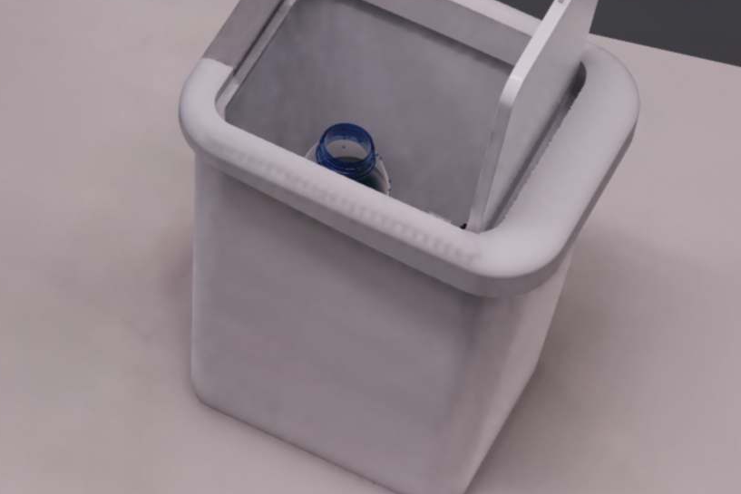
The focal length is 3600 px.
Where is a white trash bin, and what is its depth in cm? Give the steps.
Pixel: (321, 258)
Opposite edges: (178, 105), (567, 270)
Size in pixels = √((567 − 178)² + (270 − 105)²) = 423 px
True size ≈ 26.4 cm
Depth = focal length × true size ÷ size in pixels = 3600 × 26.4 ÷ 423 = 224.7 cm
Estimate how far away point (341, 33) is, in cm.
240.8
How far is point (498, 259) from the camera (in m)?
2.219
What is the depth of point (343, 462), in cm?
250.9
